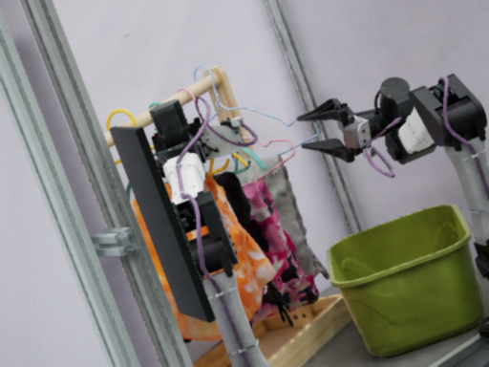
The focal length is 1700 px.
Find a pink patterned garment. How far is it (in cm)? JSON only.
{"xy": [265, 217], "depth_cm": 334.3}
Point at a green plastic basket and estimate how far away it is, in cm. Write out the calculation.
Location: (382, 287)
Endpoints: (346, 305), (473, 260)
Size in the image = sqrt((473 - 346)^2 + (305 - 260)^2) = 135 px
Actual size ≈ 25.0 cm
Distance from the camera = focal length * actual size / size in the image = 1700 * 25.0 / 135 = 314.8 cm
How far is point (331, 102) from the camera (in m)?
3.368
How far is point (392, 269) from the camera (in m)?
3.124
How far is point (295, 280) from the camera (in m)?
3.386
